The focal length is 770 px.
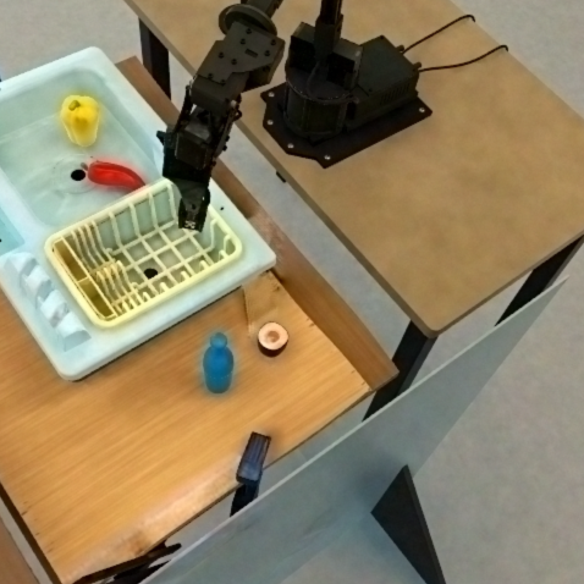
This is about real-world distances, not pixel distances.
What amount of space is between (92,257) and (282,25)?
543 mm

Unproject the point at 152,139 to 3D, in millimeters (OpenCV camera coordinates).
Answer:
(-167, -181, 929)

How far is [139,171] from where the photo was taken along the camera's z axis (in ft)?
3.196

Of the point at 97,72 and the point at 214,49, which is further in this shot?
the point at 97,72

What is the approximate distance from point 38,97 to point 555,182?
708mm

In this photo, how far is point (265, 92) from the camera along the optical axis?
1.123 metres

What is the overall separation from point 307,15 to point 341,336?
0.574 m

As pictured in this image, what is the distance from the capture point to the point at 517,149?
1.122 metres

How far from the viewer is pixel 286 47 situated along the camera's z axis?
1182mm

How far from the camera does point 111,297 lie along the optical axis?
85.0 centimetres

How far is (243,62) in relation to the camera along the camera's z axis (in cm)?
67.7

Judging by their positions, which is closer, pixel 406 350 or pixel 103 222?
pixel 103 222

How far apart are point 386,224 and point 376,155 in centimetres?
11.8

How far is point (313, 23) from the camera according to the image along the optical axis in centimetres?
121.5

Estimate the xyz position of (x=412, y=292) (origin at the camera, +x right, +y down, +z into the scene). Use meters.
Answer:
(0.154, 0.001, 0.978)

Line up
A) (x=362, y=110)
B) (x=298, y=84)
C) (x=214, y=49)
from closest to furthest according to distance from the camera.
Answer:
1. (x=214, y=49)
2. (x=298, y=84)
3. (x=362, y=110)

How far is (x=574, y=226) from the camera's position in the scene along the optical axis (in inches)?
41.70
